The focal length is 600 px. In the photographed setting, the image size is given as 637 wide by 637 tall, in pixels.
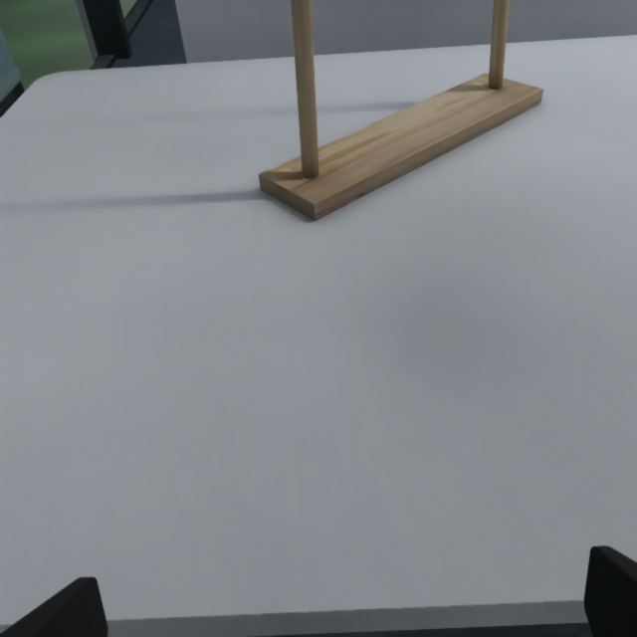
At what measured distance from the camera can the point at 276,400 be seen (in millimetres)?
370

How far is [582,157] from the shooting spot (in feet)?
1.902

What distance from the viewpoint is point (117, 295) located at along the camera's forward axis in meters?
0.458

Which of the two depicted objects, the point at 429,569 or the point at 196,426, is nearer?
the point at 429,569

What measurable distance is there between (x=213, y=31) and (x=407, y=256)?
2.912 feet

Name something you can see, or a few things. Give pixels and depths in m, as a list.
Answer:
- wooden rack [310, 186]: 0.531 m

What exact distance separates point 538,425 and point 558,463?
26mm

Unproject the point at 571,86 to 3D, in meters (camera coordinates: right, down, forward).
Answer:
(0.299, -0.274, 0.712)

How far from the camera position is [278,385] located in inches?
14.93

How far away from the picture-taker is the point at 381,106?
69.7cm

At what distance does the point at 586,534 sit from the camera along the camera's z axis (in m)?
0.294

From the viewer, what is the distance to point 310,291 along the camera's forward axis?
1.473 ft

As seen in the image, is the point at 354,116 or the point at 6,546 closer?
the point at 6,546

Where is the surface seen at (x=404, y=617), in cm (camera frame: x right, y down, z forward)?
(4.0, 13.9, 28.0)

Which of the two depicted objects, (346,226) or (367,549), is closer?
(367,549)

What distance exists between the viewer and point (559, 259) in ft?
1.513

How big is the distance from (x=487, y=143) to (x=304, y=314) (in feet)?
1.021

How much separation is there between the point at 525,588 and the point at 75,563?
21.6 centimetres
